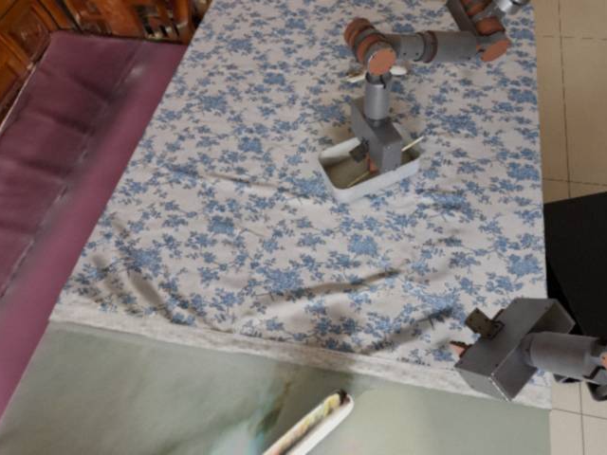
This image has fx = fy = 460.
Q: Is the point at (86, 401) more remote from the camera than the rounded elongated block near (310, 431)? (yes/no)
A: Yes.
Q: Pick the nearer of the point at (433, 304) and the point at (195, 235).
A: point at (433, 304)
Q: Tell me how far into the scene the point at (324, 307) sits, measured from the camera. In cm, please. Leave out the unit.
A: 92.1
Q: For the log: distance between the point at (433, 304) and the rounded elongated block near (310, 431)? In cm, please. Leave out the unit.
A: 33.7
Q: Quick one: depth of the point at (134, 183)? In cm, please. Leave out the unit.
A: 116.0
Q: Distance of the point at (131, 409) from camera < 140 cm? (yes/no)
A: Yes.
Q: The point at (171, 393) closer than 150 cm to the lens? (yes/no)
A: Yes.
